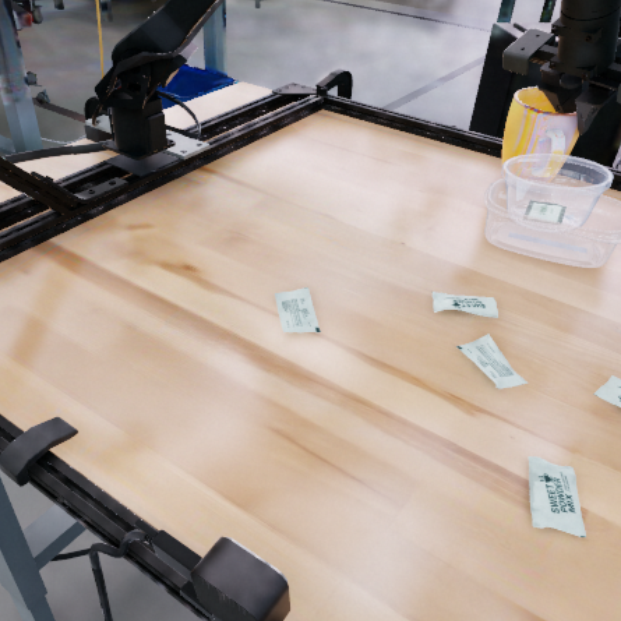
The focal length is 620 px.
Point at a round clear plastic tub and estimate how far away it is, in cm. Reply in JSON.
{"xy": [536, 180], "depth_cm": 68.9}
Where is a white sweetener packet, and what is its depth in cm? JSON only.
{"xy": [296, 313], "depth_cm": 56.4}
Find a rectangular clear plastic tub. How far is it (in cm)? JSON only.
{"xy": [609, 233], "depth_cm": 61.0}
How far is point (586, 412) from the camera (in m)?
0.484
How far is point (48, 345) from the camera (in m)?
0.523
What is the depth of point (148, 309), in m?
0.567
